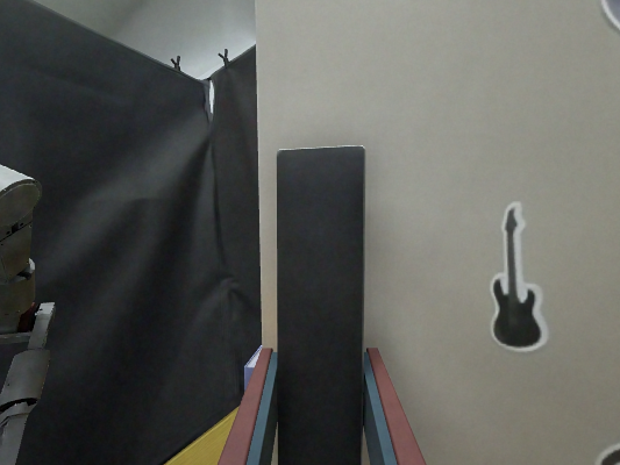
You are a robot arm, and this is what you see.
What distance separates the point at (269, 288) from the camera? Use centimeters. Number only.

11.9

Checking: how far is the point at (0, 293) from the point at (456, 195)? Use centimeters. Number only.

70.7

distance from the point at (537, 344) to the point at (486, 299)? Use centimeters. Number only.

2.8

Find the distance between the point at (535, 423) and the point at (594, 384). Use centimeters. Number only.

2.9

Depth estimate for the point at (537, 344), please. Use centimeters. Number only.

9.7

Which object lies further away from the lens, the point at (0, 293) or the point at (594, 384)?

point at (0, 293)

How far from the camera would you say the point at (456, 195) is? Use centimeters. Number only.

10.0

